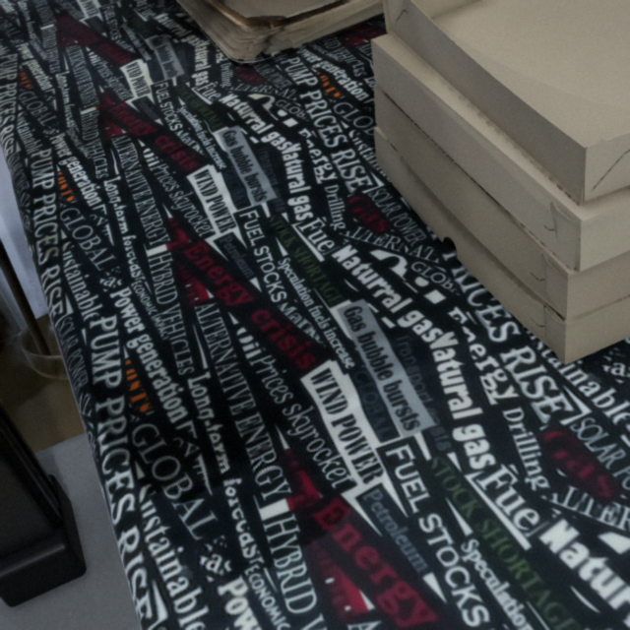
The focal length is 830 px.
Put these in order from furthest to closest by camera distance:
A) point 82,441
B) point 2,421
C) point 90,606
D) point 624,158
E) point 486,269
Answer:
point 82,441
point 90,606
point 2,421
point 486,269
point 624,158

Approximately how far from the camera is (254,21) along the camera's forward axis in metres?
1.115

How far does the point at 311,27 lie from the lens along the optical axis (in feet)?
3.585

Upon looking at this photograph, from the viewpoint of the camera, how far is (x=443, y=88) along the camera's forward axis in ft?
2.329

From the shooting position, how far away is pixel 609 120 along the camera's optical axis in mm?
635

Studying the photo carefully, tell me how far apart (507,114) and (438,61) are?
12.0 cm

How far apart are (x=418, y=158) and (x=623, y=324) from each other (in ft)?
0.796

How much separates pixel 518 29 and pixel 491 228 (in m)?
0.213

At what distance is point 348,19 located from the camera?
3.621 ft

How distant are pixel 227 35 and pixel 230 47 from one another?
26 mm

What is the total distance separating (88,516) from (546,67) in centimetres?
104.4

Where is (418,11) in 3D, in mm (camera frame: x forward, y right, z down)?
(724, 90, -264)

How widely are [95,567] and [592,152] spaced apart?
41.71 inches

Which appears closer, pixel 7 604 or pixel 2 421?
pixel 2 421

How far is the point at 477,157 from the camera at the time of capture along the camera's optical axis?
668 mm

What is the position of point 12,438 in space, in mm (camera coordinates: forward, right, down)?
(1180, -429, 175)

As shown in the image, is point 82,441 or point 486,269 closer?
point 486,269

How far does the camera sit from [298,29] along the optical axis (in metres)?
1.089

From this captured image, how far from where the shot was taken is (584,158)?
543 mm

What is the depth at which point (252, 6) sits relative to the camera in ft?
3.726

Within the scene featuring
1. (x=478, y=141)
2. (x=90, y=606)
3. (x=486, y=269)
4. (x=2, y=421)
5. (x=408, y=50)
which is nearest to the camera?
(x=478, y=141)

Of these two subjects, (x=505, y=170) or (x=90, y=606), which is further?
(x=90, y=606)

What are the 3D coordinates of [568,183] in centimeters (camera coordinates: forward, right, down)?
(57.6, 17.5, -9.1)
